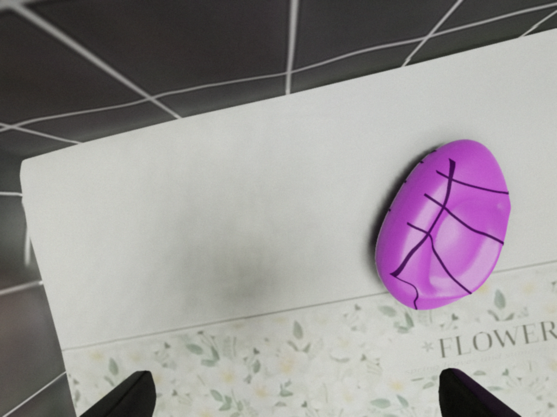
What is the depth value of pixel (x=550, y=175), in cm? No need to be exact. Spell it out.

twenty-eight centimetres

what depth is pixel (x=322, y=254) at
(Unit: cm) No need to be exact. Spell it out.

twenty-nine centimetres

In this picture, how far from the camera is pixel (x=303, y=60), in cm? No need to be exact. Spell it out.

twenty-two centimetres

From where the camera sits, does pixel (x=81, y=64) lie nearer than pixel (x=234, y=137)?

yes

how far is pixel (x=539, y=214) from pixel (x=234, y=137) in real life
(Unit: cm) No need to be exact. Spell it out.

thirty-three centimetres

